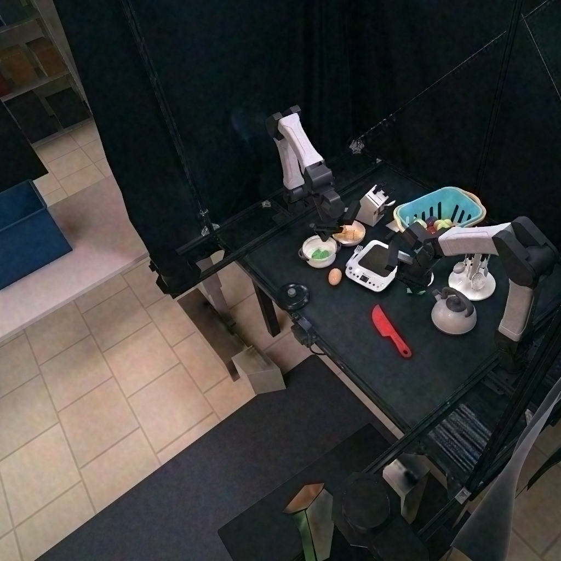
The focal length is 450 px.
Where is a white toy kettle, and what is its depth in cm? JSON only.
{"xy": [451, 322], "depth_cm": 126.1}
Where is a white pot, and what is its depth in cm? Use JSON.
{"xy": [329, 245], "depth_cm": 157.0}
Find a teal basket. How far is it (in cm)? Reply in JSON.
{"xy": [422, 203], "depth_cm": 150.2}
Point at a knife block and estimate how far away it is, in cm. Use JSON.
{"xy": [374, 207], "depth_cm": 154.4}
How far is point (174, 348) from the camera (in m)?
2.346
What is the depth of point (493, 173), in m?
1.436
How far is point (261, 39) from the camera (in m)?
1.412
